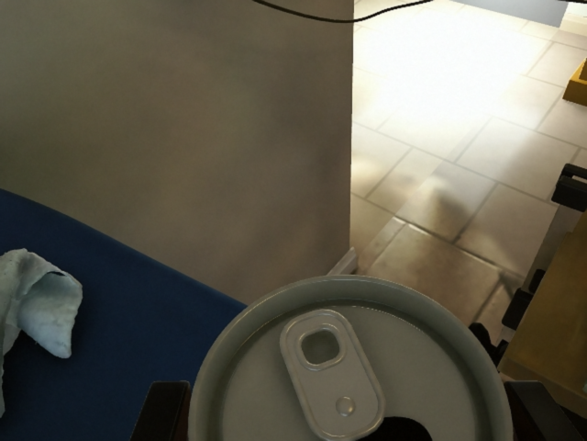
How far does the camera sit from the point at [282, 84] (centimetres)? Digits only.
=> 81.2
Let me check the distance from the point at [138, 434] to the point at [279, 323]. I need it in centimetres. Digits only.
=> 3.1
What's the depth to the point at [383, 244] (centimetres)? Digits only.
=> 147.7
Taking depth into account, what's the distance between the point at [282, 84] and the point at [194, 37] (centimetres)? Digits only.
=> 21.1
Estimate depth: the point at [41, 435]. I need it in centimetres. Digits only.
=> 26.6
